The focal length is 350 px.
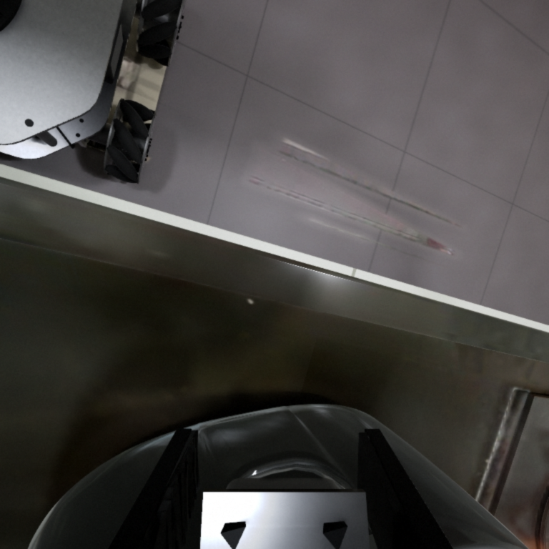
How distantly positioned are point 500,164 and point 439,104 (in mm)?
383

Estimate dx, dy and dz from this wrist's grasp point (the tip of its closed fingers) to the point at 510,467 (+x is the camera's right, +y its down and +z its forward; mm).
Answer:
(239, 115, 200)

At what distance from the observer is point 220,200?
1.027 metres

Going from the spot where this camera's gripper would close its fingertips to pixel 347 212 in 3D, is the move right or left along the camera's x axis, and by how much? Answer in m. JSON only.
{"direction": "right", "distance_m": 0.249}

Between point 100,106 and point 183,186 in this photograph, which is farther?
point 183,186

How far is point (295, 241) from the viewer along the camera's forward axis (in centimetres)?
113.2

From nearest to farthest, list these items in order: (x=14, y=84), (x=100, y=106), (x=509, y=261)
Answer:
(x=14, y=84) < (x=100, y=106) < (x=509, y=261)

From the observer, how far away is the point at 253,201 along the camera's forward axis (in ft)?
3.486

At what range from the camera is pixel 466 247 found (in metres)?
1.398

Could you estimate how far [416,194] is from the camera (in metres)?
1.271

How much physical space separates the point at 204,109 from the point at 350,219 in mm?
579

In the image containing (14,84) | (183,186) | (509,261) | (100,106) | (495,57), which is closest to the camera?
(14,84)

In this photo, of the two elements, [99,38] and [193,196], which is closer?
[99,38]

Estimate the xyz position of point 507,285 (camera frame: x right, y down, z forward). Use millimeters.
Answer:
(1020, 49, 1516)

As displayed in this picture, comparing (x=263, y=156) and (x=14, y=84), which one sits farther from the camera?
(x=263, y=156)

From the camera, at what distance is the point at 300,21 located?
1.028m

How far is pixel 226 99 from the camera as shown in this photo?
0.988m

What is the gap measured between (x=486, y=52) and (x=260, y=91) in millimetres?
913

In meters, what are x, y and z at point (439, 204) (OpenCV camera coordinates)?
(0.627, -0.268, 1.315)

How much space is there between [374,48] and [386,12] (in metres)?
0.119

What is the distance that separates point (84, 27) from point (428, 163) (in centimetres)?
111.8

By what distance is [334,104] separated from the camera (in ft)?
3.626

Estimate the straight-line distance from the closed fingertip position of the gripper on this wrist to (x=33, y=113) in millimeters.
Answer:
693

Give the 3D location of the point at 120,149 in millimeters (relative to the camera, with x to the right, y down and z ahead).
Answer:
(-357, -289, 802)

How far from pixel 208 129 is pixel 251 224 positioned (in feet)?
0.965

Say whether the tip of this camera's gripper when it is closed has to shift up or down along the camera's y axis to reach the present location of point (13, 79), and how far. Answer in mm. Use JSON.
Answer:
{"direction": "up", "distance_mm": 403}

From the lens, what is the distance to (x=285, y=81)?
3.411 ft
